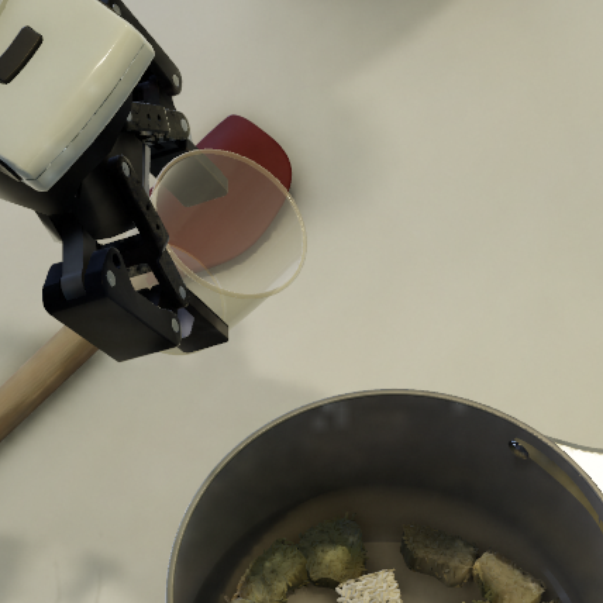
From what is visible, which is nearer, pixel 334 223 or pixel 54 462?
pixel 54 462

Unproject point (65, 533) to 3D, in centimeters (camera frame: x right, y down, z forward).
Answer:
(-11.2, 11.0, 118.8)

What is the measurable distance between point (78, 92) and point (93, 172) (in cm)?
10.9

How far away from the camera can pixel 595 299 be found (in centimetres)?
126.7

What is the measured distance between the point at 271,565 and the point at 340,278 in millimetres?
181

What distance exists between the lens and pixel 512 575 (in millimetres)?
1151

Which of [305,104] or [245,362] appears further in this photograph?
[305,104]

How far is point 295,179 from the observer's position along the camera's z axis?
1.300 meters

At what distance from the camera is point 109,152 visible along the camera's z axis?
3.033 ft

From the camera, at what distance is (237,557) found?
1.150 metres

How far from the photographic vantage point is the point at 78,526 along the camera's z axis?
3.906 ft

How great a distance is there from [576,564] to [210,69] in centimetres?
36.4

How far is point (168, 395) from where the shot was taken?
1.230 m

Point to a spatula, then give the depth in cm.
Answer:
(52, 375), 122.4 cm

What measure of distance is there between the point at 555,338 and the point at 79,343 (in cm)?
23.7

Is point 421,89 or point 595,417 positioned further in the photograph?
point 421,89

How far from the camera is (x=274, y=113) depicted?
52.04 inches

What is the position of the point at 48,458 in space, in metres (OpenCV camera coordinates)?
(-0.122, 0.076, 1.209)
